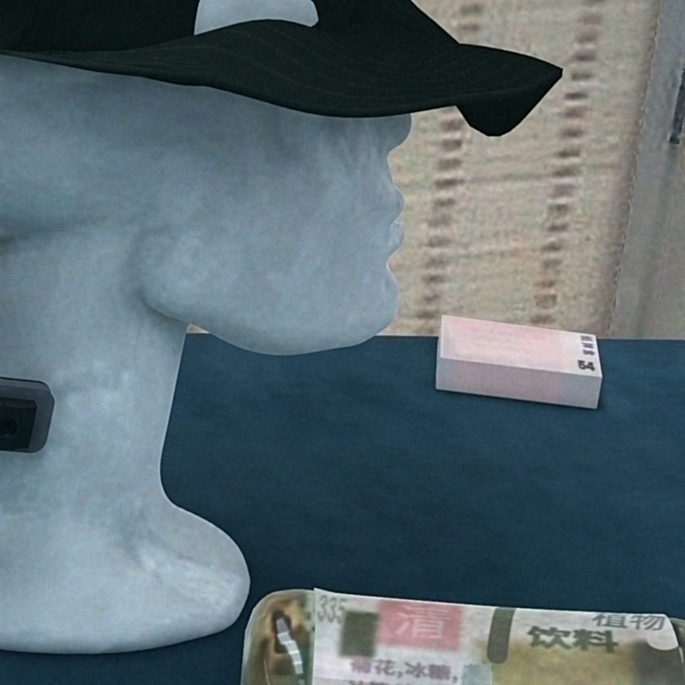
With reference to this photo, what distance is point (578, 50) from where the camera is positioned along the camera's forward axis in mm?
1055

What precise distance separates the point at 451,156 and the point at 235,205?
0.464 metres

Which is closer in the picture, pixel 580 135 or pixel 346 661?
pixel 346 661

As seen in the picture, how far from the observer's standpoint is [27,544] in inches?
26.33

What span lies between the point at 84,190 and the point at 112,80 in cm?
4.1

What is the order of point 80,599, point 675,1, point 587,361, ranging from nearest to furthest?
point 80,599 < point 587,361 < point 675,1

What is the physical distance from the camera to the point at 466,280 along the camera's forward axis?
3.604 feet

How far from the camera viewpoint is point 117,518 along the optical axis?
67.9 cm

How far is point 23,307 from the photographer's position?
0.651 m

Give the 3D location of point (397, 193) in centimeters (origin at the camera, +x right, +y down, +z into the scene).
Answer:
(1.8, -5.0, 67.2)

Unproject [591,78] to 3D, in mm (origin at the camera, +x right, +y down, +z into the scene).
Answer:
(131, -139, 1061)

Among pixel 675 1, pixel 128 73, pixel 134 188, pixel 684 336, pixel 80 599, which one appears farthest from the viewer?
pixel 684 336

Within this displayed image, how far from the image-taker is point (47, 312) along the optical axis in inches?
25.53

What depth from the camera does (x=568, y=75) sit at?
3.476 ft

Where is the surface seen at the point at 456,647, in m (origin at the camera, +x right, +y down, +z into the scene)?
(0.033, 0.088, 0.580)

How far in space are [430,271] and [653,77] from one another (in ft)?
0.520

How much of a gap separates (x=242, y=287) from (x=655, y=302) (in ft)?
1.695

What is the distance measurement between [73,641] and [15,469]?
60mm

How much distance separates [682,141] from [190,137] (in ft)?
1.714

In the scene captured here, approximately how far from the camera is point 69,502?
0.670 m

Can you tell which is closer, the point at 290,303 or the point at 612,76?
the point at 290,303

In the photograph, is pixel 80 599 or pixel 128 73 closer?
pixel 128 73

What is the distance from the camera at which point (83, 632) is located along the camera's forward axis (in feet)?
2.185
